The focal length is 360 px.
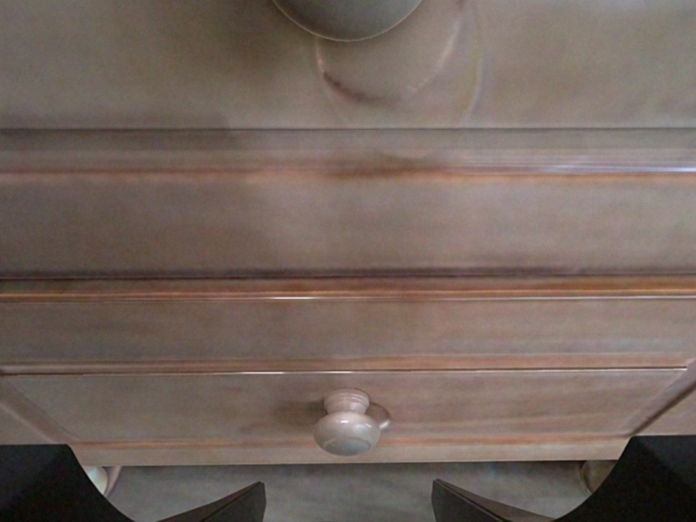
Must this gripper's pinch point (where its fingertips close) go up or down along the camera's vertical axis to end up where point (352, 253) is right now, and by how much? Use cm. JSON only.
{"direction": "up", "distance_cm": 9.3}

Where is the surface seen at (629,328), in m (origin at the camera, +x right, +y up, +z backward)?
(0.102, -0.025, -0.129)

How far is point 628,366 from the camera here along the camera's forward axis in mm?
149

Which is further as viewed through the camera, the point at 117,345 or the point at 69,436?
the point at 69,436

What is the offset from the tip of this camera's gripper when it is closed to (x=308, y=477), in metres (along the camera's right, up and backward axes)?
(-0.035, -0.099, -0.170)

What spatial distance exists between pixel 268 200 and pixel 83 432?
17.8cm

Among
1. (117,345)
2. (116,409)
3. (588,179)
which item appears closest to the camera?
(588,179)

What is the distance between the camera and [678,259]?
0.353 feet

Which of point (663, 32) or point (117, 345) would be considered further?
point (117, 345)

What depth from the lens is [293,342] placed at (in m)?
0.132

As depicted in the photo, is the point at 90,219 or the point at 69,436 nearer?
the point at 90,219

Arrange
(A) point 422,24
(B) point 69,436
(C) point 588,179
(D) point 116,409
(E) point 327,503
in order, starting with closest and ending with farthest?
(A) point 422,24 → (C) point 588,179 → (D) point 116,409 → (B) point 69,436 → (E) point 327,503

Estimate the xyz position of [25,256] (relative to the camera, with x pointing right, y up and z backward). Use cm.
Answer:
(-9.4, 0.1, -10.4)

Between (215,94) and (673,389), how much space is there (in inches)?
8.61

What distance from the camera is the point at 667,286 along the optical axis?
0.121m

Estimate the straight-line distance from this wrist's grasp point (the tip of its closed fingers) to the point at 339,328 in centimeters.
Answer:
6.8

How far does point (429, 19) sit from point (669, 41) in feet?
0.156

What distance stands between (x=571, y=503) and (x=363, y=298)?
318 millimetres

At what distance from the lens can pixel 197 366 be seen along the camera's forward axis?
0.146 metres

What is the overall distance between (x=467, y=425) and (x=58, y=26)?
207 mm

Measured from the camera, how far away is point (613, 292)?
0.390ft

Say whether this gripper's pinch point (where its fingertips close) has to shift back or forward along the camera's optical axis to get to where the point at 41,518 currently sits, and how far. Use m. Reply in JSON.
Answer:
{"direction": "back", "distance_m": 0.098}

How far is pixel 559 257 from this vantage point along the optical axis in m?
0.107

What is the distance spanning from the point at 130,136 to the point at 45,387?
0.438 ft

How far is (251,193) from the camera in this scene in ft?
0.298

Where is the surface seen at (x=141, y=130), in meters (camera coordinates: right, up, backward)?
(-0.047, 0.030, -0.081)

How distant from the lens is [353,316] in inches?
4.83
